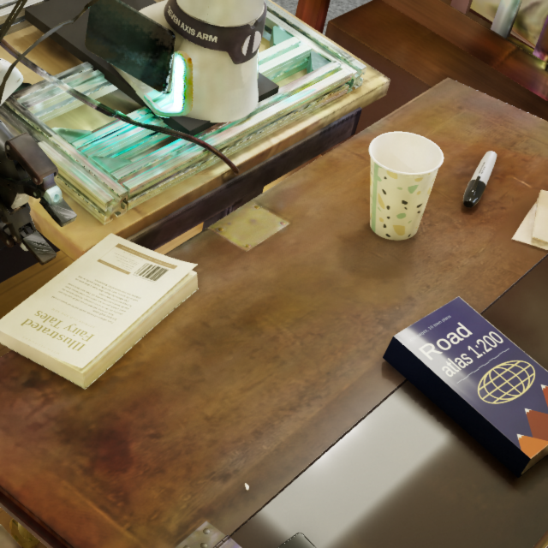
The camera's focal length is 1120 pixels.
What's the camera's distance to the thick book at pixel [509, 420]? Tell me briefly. Approximately 113 cm.
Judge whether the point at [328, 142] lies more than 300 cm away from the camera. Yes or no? no
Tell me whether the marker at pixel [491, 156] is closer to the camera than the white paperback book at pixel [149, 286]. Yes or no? no
